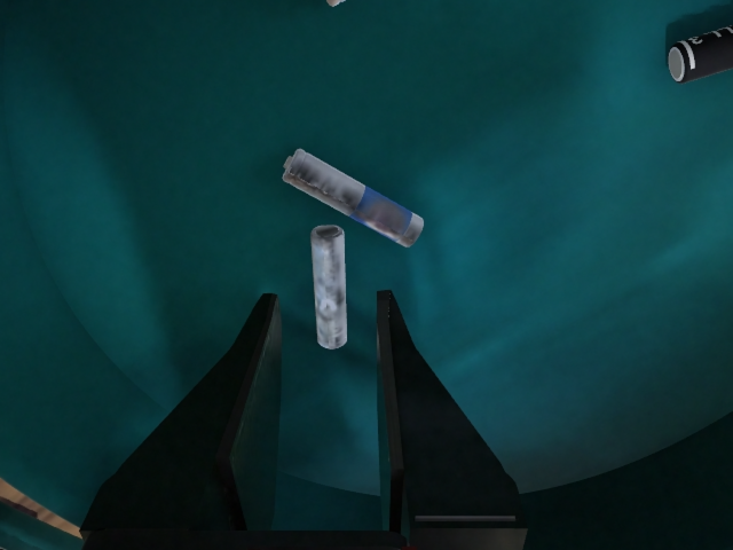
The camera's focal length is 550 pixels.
**Question:** Checking: how far is the white battery located at (324, 265) from my camera right now in mm? Leave out the unit.
**Answer:** 170

**Question:** Checking: how far is the spot at (244, 257) from my camera right now in mm? Leave out the unit.
**Answer:** 178

**Question:** Checking: how far is the spot at (643, 269) from my camera right now in mm? Leave out the unit.
**Answer:** 187

**Question:** Checking: how far is the spot at (203, 219) from my camera right now in mm? Leave out the unit.
**Answer:** 170

**Question:** Checking: how far is the spot at (515, 382) from my camera right now in mm? Leave out the unit.
**Answer:** 214

**Question:** Checking: how far is the spot at (559, 447) from my camera right now in mm? Leave out the unit.
**Answer:** 235

**Question:** how far away is the spot at (167, 150) from the camera in this shot
Report lengths in mm. Leave out the unit.
**Answer:** 157

**Question:** In three-dimensional space, how far apart are the white battery located at (324, 265) and the spot at (664, 458) in mm? Leave out the unit.
**Answer:** 176

